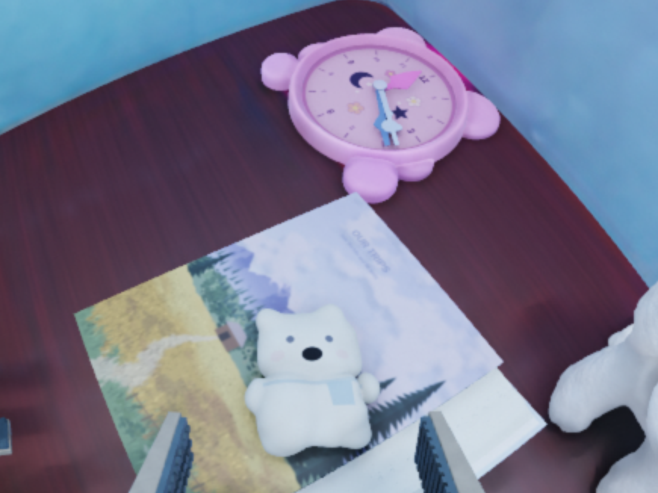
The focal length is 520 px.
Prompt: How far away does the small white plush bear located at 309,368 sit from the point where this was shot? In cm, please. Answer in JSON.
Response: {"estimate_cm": 22.8}

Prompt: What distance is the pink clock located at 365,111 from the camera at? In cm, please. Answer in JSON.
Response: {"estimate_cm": 45.6}

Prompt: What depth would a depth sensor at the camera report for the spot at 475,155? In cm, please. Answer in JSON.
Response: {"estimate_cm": 45.0}

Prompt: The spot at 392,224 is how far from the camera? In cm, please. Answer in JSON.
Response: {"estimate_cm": 40.9}

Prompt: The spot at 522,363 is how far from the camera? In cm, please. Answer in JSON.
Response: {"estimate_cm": 35.4}

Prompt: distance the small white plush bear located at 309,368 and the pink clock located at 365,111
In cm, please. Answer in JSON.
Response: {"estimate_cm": 29.1}

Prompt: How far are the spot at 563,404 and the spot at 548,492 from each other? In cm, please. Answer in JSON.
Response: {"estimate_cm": 6.3}

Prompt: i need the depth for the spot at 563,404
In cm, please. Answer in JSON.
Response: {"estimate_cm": 31.3}

